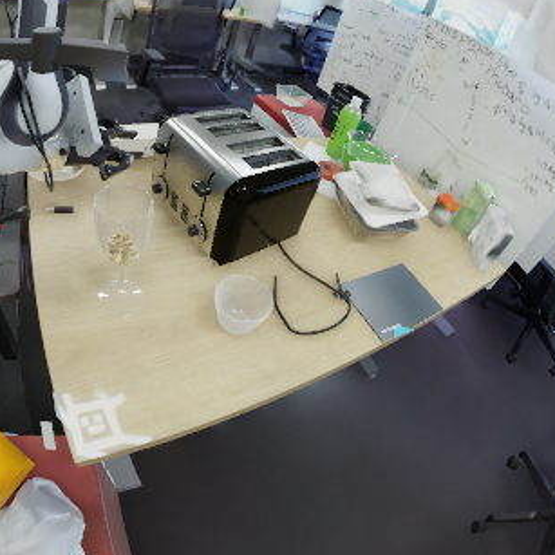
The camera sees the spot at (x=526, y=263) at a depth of 49.8 inches.
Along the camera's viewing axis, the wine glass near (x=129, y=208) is 20.0 inches out.
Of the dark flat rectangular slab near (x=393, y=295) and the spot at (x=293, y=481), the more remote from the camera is the spot at (x=293, y=481).
